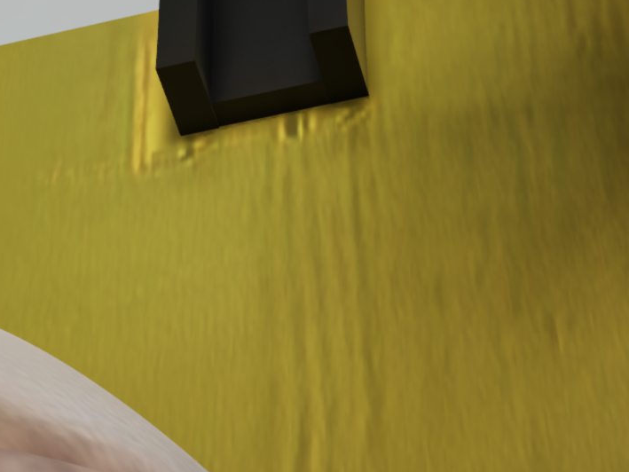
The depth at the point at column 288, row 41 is 64.3 cm.
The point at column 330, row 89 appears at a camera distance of 62.7 cm.
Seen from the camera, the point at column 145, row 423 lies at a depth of 41.3 cm.
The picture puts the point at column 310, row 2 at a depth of 62.6 cm.
